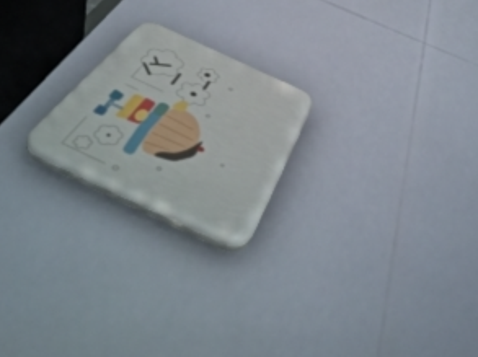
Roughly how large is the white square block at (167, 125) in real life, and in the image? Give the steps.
Real size ~ 5.6 cm
Edge pixels: (78, 84), (278, 177)
Size in pixels = sqrt((278 - 78)**2 + (177 - 84)**2) = 221 px
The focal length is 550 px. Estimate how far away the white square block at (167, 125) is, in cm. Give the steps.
Depth = focal length * real size / size in pixels = 550 * 5.6 / 221 = 13.9 cm
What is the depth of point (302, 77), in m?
0.18
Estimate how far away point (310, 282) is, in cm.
12.8
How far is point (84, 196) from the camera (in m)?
0.13
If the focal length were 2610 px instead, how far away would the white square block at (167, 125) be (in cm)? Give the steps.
Depth = focal length * real size / size in pixels = 2610 * 5.6 / 221 = 66.1 cm
